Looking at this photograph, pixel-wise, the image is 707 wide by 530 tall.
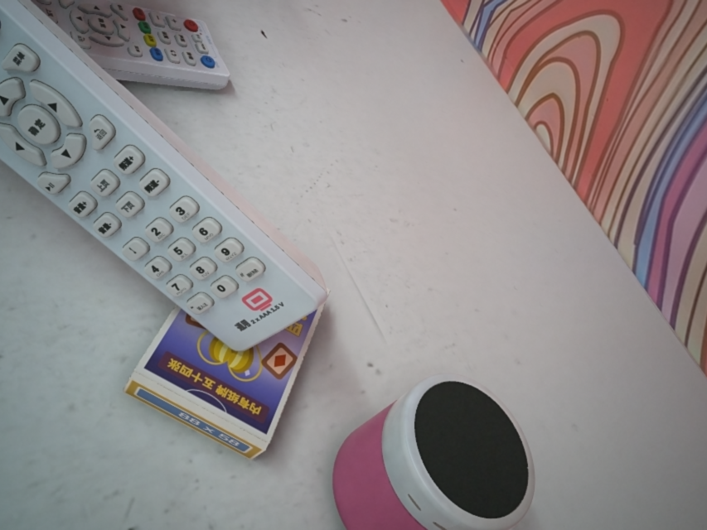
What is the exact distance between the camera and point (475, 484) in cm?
22.7

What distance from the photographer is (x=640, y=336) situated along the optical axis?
1.501 feet

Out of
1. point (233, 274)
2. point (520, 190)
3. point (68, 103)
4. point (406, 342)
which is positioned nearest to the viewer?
point (68, 103)

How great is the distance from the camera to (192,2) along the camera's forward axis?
0.41 meters

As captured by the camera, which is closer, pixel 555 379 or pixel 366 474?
pixel 366 474

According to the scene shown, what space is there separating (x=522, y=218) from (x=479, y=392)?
0.24m

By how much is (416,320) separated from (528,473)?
12.0 centimetres

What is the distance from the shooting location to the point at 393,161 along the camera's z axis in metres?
0.43

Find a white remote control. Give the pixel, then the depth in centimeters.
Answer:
[30, 71], 18.5 centimeters

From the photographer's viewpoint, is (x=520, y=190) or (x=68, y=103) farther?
(x=520, y=190)

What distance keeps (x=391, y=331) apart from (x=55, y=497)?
17.7 cm

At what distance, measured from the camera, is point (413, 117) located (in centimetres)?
47.4

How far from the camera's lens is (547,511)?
315 mm

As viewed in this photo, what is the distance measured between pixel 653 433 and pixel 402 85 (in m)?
0.31

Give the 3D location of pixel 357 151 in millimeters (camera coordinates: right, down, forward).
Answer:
(3, -75, 412)

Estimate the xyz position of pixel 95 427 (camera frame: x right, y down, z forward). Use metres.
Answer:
(-0.094, 0.059, 0.228)

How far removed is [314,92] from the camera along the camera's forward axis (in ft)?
1.40

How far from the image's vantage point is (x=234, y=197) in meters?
0.22
